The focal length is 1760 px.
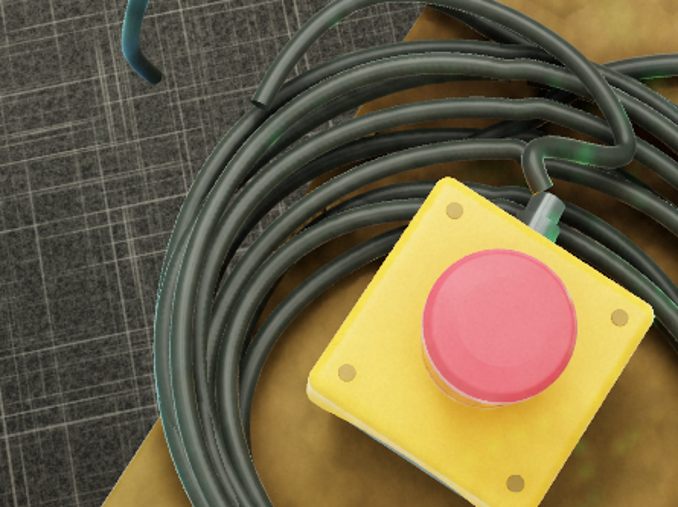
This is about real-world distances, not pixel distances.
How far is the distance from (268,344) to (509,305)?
0.383ft

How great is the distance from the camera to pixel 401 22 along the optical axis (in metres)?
1.208

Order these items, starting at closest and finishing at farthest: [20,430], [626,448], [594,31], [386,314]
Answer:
[386,314] < [626,448] < [594,31] < [20,430]

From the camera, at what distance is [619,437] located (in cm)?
55.1

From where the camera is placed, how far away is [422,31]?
0.592 metres

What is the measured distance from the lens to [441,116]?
1.858 ft

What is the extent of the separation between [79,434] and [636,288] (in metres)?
0.662

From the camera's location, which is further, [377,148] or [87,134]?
[87,134]

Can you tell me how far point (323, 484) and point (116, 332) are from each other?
0.626m

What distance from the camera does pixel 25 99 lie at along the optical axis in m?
1.212

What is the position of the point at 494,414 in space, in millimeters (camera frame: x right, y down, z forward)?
(44, 46, 500)

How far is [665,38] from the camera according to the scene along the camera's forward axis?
58.5 cm

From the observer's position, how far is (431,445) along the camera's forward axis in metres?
0.498

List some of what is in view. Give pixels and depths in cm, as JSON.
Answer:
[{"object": "yellow emergency stop box", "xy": [482, 392], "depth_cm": 46.1}]

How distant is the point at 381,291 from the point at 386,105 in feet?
0.329

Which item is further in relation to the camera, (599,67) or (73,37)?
(73,37)

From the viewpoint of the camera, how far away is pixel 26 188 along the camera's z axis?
3.920 ft

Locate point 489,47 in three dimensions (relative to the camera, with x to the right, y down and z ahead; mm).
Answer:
(49, -67, 574)
